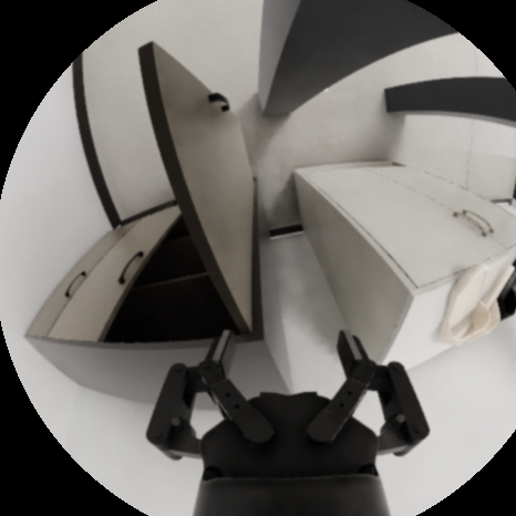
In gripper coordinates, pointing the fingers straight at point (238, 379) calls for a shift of 7 cm to the left and 14 cm down.
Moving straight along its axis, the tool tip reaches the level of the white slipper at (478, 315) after 7 cm.
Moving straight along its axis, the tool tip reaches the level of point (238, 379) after 6 cm.
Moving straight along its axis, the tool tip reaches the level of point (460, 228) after 17 cm.
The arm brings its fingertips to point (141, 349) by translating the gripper 19 cm to the left, 7 cm down and 3 cm forward.
